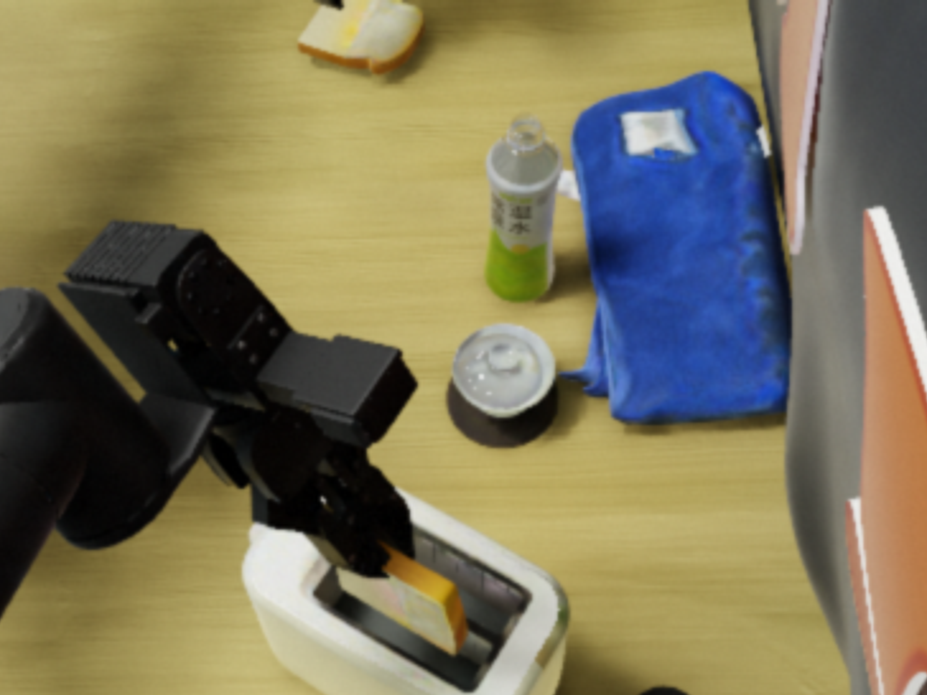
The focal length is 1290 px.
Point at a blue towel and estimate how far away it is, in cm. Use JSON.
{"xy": [673, 350], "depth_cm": 112.3}
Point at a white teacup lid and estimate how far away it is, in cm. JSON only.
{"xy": [485, 367], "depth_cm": 110.0}
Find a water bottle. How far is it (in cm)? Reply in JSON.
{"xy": [528, 202], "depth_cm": 106.6}
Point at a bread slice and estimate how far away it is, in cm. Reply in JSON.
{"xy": [396, 596], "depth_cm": 83.3}
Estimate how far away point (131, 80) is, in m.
1.38
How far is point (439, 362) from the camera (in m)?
1.19
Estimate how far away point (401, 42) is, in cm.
132.2
